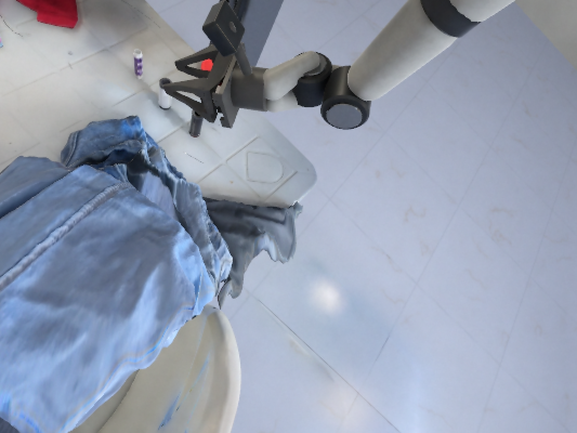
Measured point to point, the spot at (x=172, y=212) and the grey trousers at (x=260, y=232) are 137 millimeters apart.
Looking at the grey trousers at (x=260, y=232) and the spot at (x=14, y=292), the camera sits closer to the spot at (x=14, y=292).
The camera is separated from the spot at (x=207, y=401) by 403 millimeters.
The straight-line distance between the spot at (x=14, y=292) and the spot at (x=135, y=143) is 267 millimeters.
